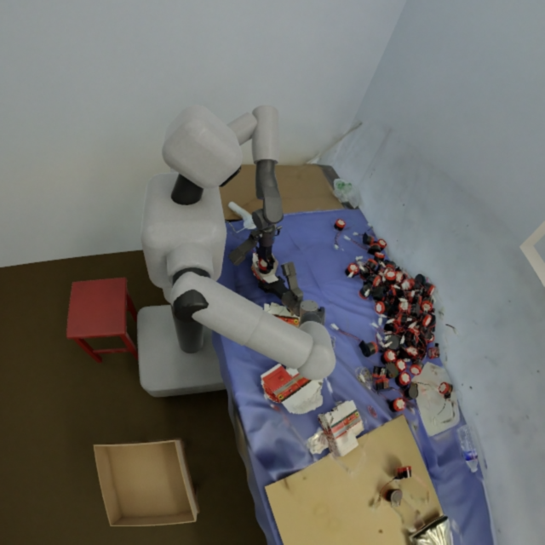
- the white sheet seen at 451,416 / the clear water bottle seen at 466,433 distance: 107 mm.
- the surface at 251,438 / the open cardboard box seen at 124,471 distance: 534 mm.
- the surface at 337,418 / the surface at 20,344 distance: 1960 mm.
